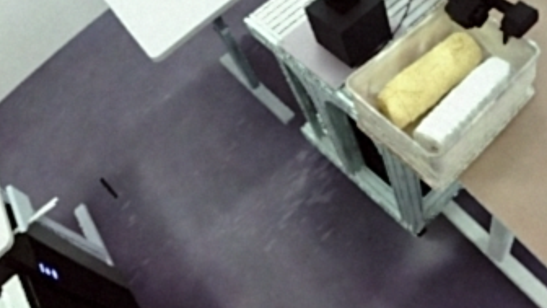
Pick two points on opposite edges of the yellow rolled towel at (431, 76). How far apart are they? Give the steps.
Actual size ≈ 21.5 cm
Opposite edges: (385, 113), (475, 41)
Size in pixels = sqrt((475 - 385)^2 + (113 - 41)^2) = 115 px
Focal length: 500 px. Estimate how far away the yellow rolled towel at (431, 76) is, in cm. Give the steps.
Distance from the camera = focal length * actual size / size in pixels = 500 * 21.5 / 115 = 93.5 cm
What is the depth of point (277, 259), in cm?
177.0
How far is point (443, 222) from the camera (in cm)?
171.0
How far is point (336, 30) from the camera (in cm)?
112.8
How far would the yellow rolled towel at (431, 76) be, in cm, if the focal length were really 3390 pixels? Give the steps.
Distance from the camera = focal length * actual size / size in pixels = 3390 * 21.5 / 115 = 633.8 cm
